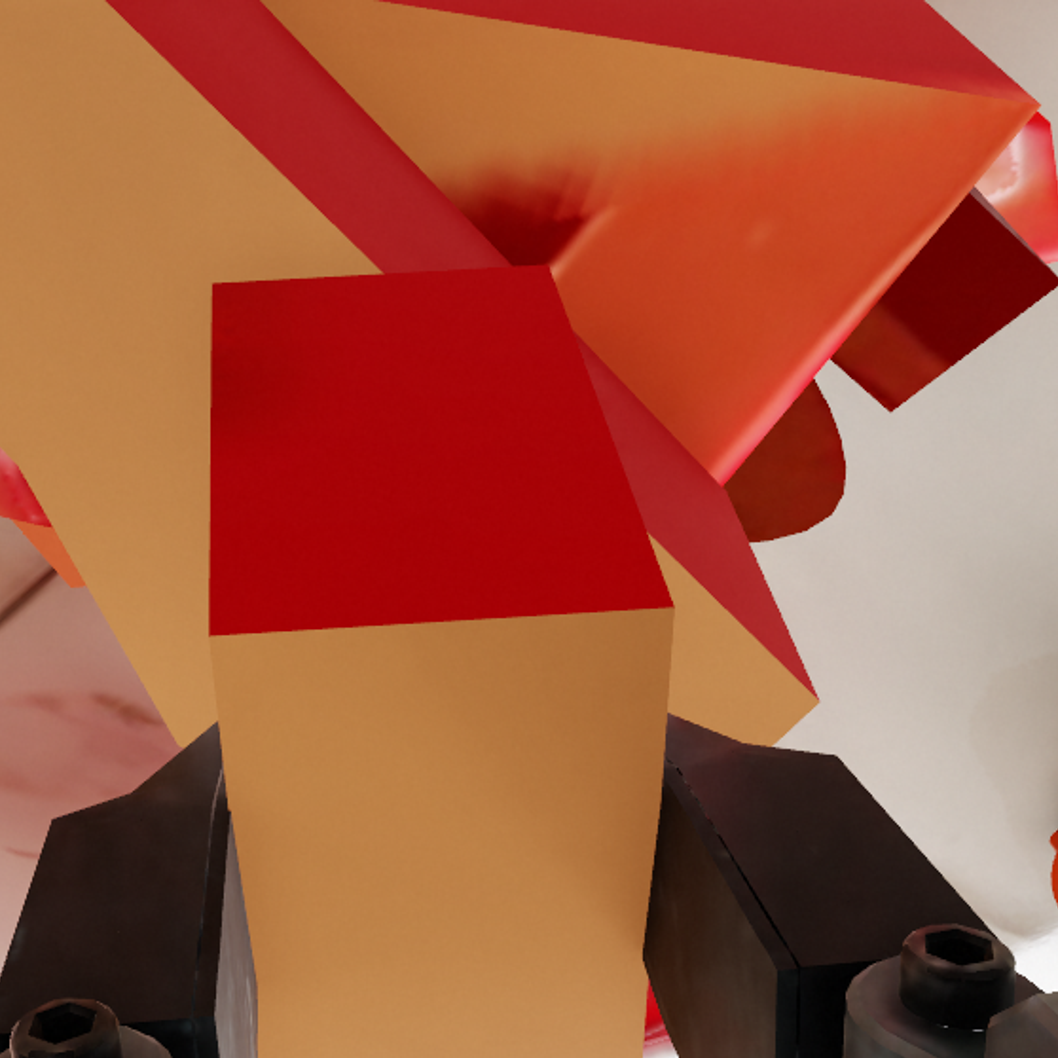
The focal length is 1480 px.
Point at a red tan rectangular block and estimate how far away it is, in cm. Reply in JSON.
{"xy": [408, 732], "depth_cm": 9.8}
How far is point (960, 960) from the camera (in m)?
0.07
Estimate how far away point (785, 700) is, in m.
0.19
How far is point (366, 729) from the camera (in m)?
0.10
